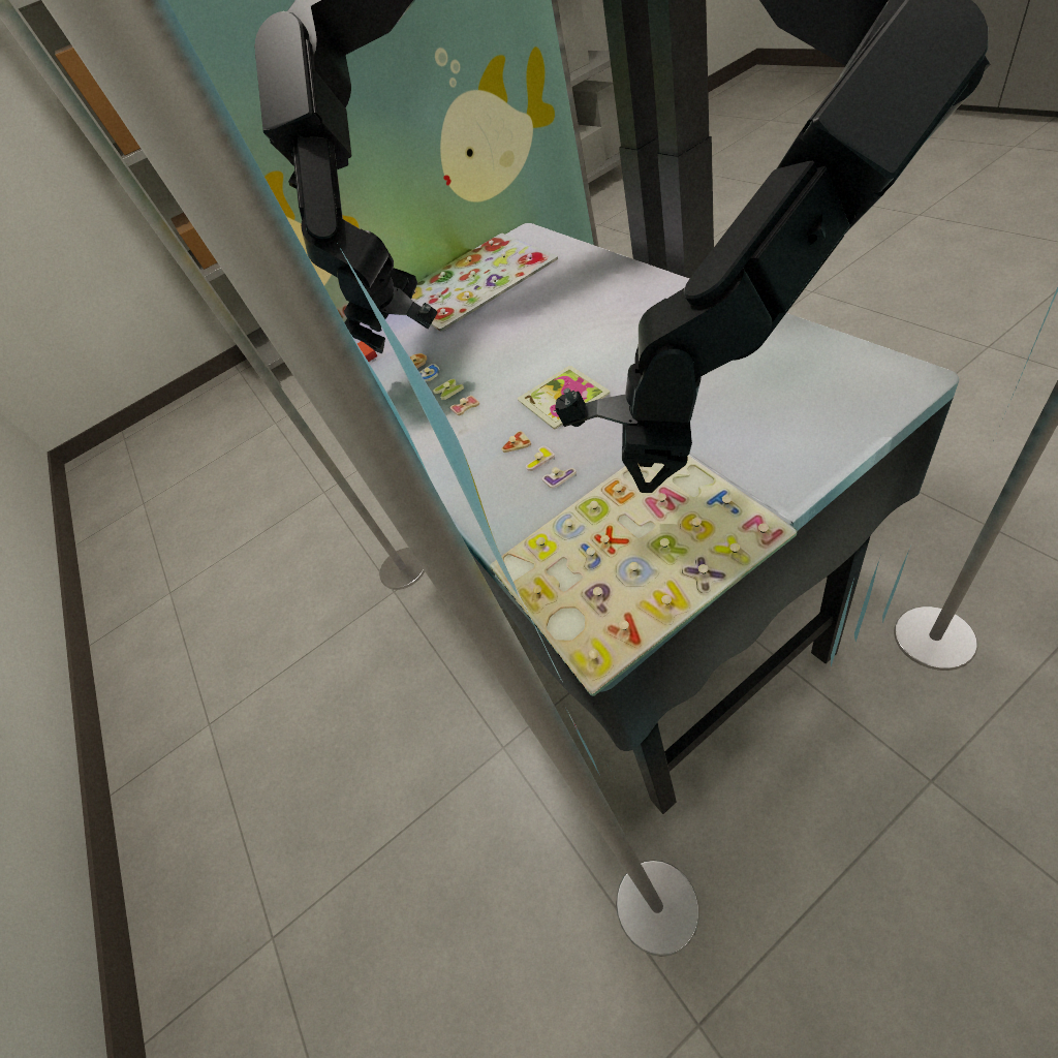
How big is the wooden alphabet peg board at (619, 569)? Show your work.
True span: about 28.9 cm
Edges: (540, 631), (729, 483)
Span in pixels = sqrt((729 - 540)^2 + (631 - 483)^2) = 240 px
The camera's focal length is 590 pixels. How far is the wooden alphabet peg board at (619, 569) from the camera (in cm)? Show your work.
Depth = focal length * true span / span in pixels = 590 * 28.9 / 240 = 71.0 cm
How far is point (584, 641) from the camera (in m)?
0.63
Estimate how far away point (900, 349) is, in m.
1.83
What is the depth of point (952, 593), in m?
1.13
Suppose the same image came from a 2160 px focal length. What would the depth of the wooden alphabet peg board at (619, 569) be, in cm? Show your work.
Depth = focal length * true span / span in pixels = 2160 * 28.9 / 240 = 260.1 cm
